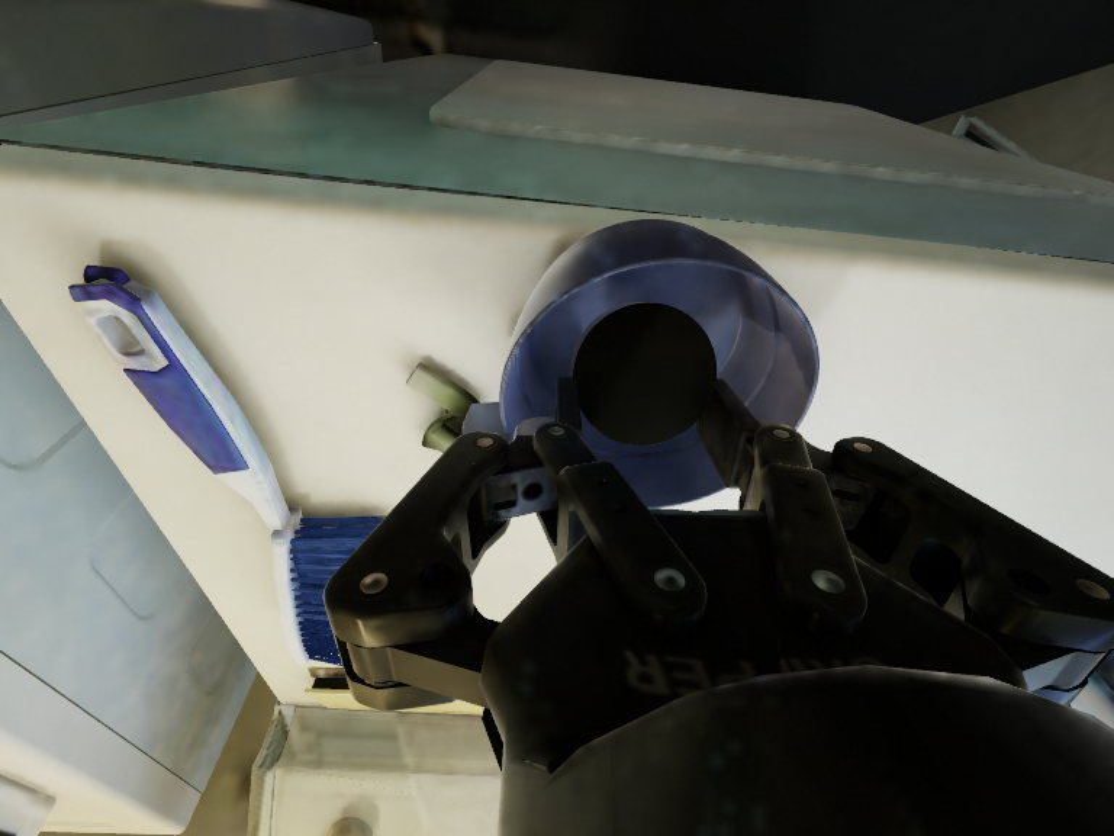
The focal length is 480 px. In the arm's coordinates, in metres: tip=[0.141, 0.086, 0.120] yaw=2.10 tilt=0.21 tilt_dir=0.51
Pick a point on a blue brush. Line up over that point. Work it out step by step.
Blue brush: pixel (180, 373)
Going straight down, the gripper lands at: (625, 343)
Offset right in the picture ≈ -0.184 m
Offset up in the picture ≈ -0.011 m
Picture right, in the arm's axes = (cos(yaw), sin(yaw)) = (cos(2.10), sin(2.10)) = (-0.505, 0.863)
Picture up, in the arm's axes = (-sin(yaw), cos(yaw)) = (-0.863, -0.505)
Move = offset right * picture right + offset up * picture up = -0.184 * (-0.505, 0.863) + (-0.011) * (-0.863, -0.505) = (0.102, -0.153) m
Target = tip + move = (0.141, 0.086) + (0.102, -0.153) = (0.243, -0.067) m
Length of the move = sqrt(0.102^2 + (-0.153)^2) = 0.184 m
Lined up before the move (within 0.02 m)? 0.184 >= 0.02, so no
